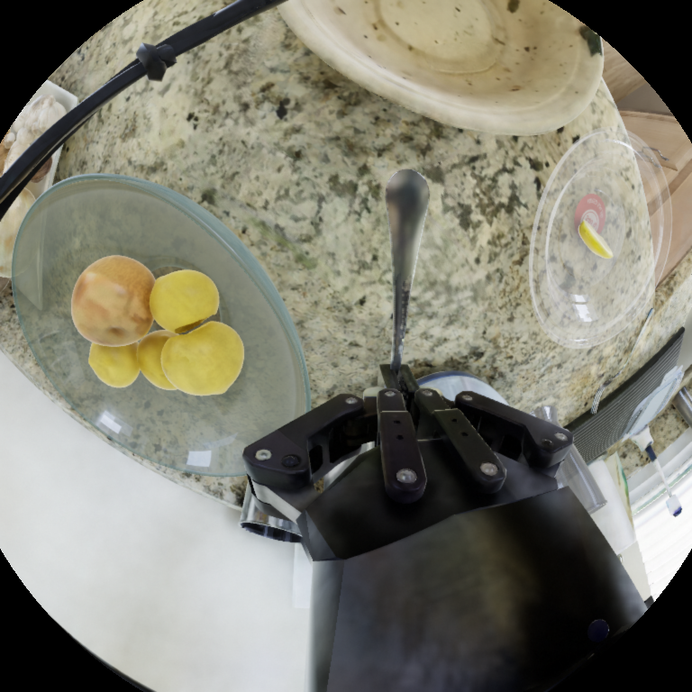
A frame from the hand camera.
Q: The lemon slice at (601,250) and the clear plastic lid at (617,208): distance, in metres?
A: 0.065 metres
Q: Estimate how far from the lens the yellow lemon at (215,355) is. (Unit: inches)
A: 7.8 inches
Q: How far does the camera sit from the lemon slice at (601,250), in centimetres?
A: 17.1 centimetres
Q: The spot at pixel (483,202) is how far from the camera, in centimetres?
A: 18.2 centimetres
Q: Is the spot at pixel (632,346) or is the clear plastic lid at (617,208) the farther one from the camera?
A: the spot at pixel (632,346)
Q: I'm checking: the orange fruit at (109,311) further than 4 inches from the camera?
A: yes
